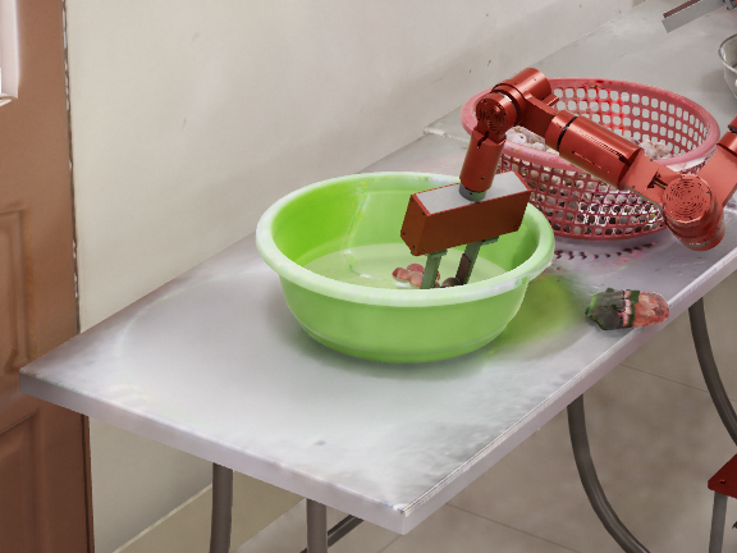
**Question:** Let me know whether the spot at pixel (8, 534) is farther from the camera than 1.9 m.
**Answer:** yes

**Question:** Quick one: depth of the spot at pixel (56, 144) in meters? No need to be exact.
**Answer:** 3.0 m

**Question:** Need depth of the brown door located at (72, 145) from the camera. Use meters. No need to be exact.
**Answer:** 3.0 m

